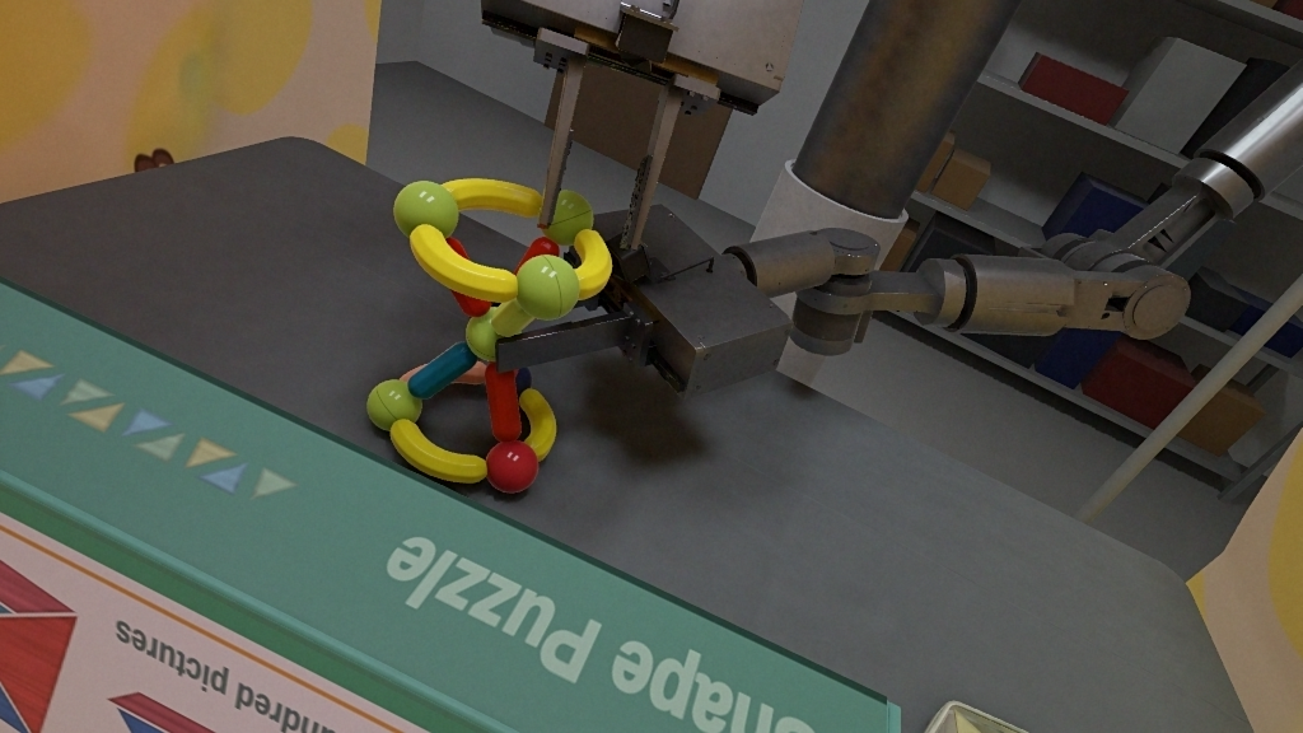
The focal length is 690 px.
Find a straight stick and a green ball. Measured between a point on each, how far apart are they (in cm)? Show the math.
Straight stick: at (507, 429), depth ~ 43.4 cm
Green ball: at (401, 405), depth ~ 44.1 cm
Offset across the image ~ 7.1 cm
Depth offset = 44.1 - 43.4 = 0.7 cm
Straight-line distance = sqrt(offset across the image**2 + depth offset**2) = sqrt(7.1**2 + 0.7**2) = 7.1 cm
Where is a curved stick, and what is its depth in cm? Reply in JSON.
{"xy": [545, 437], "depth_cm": 46.8}
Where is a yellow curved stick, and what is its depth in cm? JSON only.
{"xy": [593, 267], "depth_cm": 38.3}
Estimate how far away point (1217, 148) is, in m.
0.647
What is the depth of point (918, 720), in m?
0.413
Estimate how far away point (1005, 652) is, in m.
0.483
